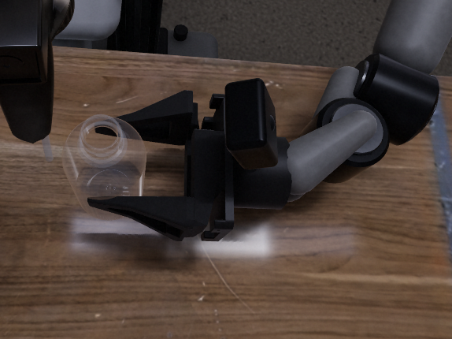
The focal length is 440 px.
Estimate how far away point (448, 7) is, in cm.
35.6
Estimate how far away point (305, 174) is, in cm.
31.8
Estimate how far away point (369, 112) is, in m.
0.34
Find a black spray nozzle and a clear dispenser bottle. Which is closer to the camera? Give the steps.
Black spray nozzle: pixel (13, 58), depth ≈ 8.5 cm
Clear dispenser bottle: pixel (105, 160), depth ≈ 28.7 cm
Compare the depths: 8.5 < 28.7
Answer: black spray nozzle
